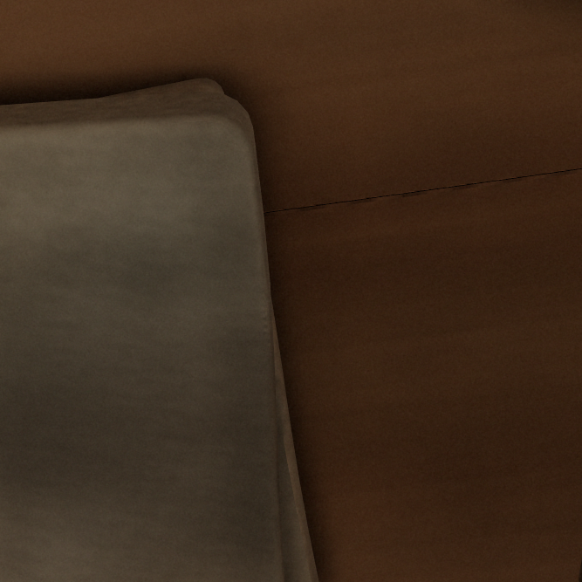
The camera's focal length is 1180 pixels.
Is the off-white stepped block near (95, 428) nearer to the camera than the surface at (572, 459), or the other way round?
The off-white stepped block near (95, 428).
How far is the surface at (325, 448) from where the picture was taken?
20 cm.
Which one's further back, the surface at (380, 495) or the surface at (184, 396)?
The surface at (380, 495).
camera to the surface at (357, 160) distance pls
18 cm.
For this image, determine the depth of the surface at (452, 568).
22 cm.
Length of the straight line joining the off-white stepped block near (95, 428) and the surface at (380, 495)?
6 cm.
